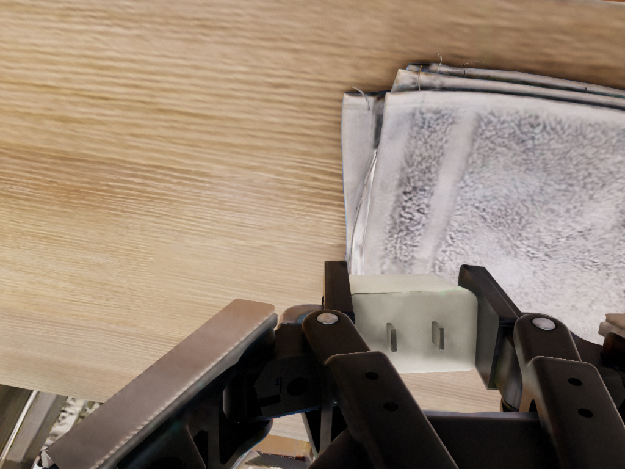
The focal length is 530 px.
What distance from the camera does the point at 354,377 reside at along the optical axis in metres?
0.096

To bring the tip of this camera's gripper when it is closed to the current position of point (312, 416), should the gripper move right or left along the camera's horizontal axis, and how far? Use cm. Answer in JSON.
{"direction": "left", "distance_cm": 2.8}

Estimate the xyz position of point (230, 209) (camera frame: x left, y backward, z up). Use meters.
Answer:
(0.046, -0.301, 0.014)

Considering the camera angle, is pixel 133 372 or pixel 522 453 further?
pixel 133 372

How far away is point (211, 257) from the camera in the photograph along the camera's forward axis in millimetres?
337

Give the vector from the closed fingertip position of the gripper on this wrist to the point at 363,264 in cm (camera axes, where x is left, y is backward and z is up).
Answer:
(0.1, -11.3, 0.3)

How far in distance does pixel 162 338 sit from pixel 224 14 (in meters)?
0.285

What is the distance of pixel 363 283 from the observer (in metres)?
0.171

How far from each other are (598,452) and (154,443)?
0.068 m

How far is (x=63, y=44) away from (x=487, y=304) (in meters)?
0.214

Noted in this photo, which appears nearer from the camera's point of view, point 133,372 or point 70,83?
point 70,83

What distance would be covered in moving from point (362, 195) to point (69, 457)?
19.6 cm

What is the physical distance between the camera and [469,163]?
225 millimetres

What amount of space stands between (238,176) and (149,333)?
201 millimetres

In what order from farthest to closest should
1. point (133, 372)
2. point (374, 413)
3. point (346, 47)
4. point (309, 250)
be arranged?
point (133, 372) > point (309, 250) > point (346, 47) > point (374, 413)

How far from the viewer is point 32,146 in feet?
0.960

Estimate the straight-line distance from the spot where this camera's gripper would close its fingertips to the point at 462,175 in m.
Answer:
0.080

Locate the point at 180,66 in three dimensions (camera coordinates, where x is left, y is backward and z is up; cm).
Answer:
(5.9, -23.8, 7.5)

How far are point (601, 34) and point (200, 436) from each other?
0.637 ft

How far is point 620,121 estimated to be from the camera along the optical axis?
19.7 cm

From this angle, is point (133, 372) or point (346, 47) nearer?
point (346, 47)

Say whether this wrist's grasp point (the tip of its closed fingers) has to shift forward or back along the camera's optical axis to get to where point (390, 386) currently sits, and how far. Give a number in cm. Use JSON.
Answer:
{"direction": "back", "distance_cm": 8.0}

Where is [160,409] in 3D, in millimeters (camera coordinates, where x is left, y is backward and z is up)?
(25, -87, -29)

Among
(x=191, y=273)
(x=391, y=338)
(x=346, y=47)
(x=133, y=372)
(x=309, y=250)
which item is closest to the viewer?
(x=391, y=338)

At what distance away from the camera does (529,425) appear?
3.76 inches

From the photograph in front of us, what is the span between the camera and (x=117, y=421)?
8.3 centimetres

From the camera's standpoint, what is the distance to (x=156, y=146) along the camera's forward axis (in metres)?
0.276
